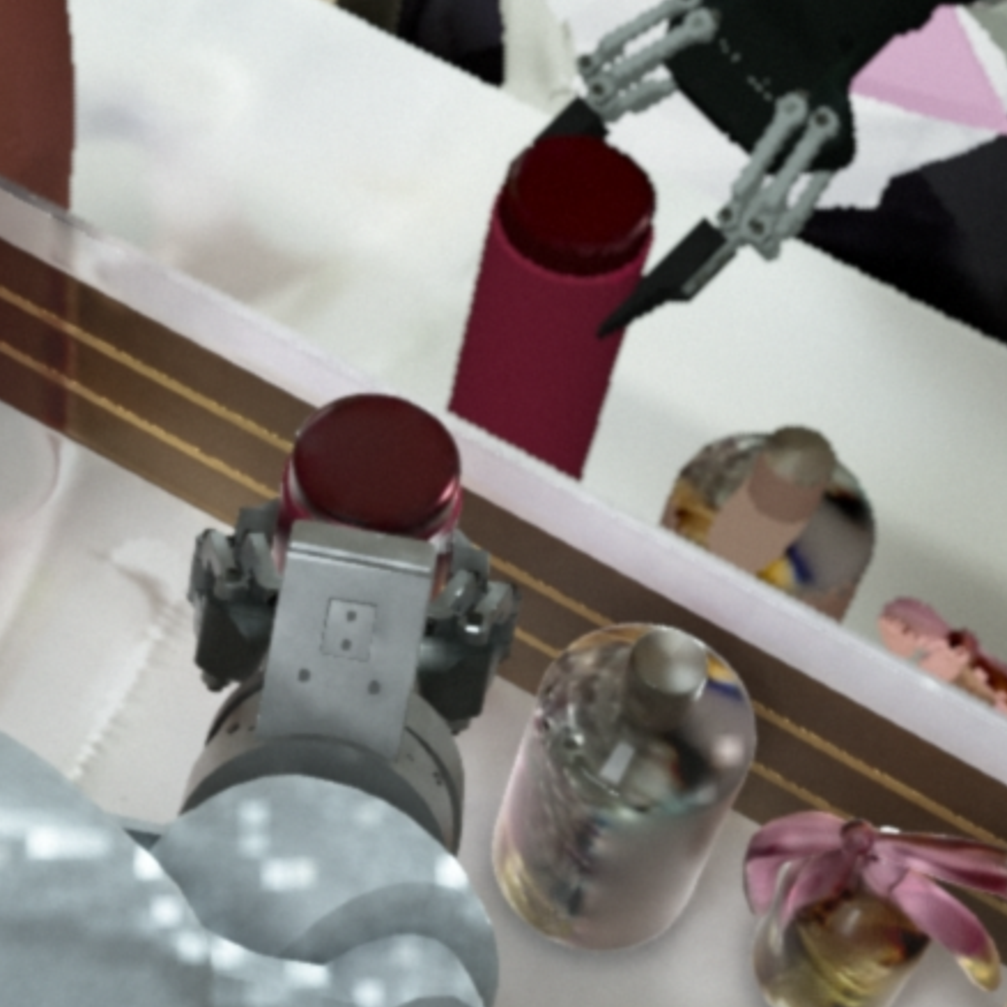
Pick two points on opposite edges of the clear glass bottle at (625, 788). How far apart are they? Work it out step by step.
Real size ~ 7.8 cm
Endpoints: (519, 753), (723, 821)
Size in the image = sqrt((723 - 519)**2 + (821 - 753)**2) = 215 px
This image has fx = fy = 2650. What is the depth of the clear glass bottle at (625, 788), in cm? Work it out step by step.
Distance from the camera = focal length * real size / size in the image = 2650 * 7.8 / 215 = 96.1 cm
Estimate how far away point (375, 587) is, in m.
0.685
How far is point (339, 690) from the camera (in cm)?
69.3
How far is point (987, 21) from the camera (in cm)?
73.5
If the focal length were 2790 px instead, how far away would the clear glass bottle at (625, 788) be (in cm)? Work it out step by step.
Distance from the camera = focal length * real size / size in the image = 2790 * 7.8 / 215 = 101.2 cm
